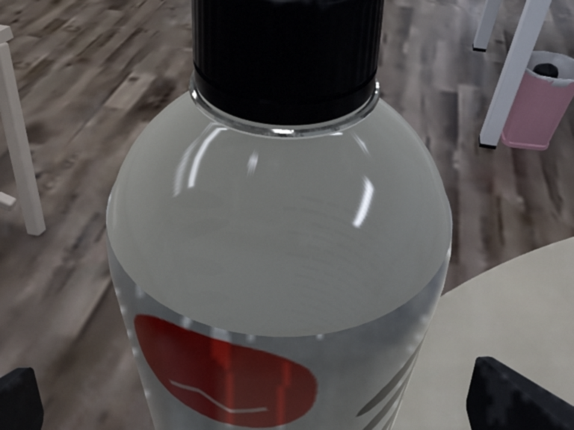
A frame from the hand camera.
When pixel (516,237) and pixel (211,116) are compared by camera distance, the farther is pixel (516,237).
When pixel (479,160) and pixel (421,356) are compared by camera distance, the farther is pixel (479,160).
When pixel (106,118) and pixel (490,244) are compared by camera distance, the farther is pixel (106,118).
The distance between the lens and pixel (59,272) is 4.1 ft.
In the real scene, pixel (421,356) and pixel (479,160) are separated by 4.8 ft, point to point.
